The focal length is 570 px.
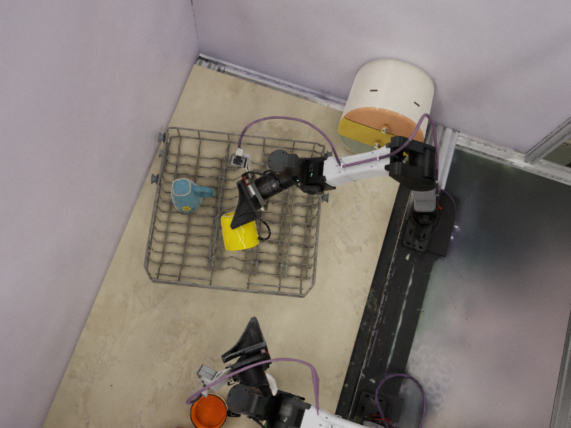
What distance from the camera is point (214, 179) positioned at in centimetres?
164.3

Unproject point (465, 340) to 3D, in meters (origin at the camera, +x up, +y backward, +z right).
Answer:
(-0.346, -1.558, 0.492)

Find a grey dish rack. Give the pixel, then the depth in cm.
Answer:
(166, 155), 158.0 cm

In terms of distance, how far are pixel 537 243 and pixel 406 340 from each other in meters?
0.49

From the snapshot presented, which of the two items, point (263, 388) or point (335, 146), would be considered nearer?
point (263, 388)

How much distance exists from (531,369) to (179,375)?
0.95 m

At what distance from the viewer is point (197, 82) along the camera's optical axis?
1724mm

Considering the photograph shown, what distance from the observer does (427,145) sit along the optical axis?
127.0 centimetres

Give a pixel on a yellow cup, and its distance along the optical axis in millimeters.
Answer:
[243, 234], 1417 millimeters

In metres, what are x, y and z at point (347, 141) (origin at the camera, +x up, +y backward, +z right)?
(0.205, -1.610, 0.175)

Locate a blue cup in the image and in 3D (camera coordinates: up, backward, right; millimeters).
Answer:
(188, 200), at (37, -1527, -260)

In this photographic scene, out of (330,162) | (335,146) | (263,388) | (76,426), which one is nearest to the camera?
(263,388)

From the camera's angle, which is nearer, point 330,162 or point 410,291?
point 330,162

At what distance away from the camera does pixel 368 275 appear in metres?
1.59

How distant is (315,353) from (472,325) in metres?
0.44

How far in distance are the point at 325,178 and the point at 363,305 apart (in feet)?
1.38

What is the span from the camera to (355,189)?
1.66m

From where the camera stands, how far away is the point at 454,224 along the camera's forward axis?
1648 millimetres

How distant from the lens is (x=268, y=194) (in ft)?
4.63

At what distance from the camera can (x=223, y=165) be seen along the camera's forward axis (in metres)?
1.66
